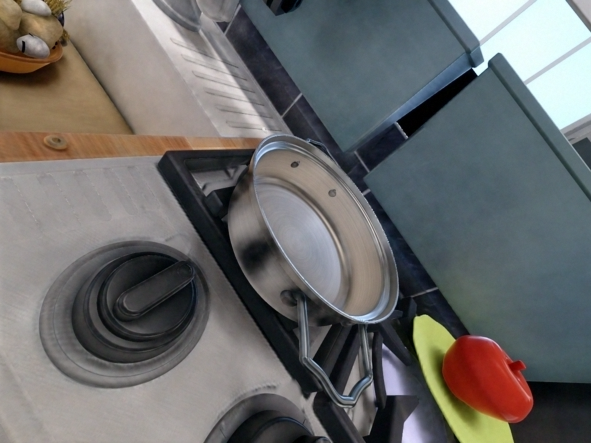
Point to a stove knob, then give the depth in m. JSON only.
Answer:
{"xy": [150, 312], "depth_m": 0.071}

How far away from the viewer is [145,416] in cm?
6.9

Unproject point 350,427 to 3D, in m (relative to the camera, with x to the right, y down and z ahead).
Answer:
(0.025, 0.094, 0.105)

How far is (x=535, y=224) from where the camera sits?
0.164 metres

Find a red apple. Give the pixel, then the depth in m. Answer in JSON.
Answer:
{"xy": [468, 362], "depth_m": 0.143}

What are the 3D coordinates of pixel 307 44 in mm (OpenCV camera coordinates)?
(11, -162, 210)

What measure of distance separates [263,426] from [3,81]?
0.303m

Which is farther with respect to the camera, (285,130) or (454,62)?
(285,130)

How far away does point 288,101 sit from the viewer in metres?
0.268

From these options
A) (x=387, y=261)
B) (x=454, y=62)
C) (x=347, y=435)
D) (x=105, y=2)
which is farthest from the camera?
(x=105, y=2)

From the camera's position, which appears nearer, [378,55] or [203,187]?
[203,187]

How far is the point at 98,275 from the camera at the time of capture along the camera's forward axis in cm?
7.0

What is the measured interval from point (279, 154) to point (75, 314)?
0.331 feet

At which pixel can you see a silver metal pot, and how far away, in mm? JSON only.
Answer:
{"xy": [312, 235], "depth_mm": 144}

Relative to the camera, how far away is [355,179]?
0.838 feet

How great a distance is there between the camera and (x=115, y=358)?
6.7 cm

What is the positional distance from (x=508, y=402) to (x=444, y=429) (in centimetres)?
5.6

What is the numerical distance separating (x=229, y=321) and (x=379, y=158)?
210 mm

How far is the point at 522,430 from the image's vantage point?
186 mm

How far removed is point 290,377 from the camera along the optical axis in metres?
0.108
